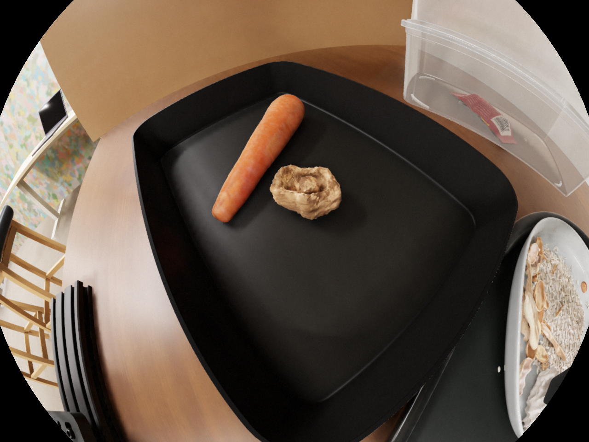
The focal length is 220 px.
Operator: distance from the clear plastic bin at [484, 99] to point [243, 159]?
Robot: 9.8 inches
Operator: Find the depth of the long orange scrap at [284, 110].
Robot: 6.0 inches
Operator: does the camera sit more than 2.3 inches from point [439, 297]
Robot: yep
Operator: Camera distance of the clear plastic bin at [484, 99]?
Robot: 5.3 inches
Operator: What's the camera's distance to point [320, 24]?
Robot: 12.2 inches
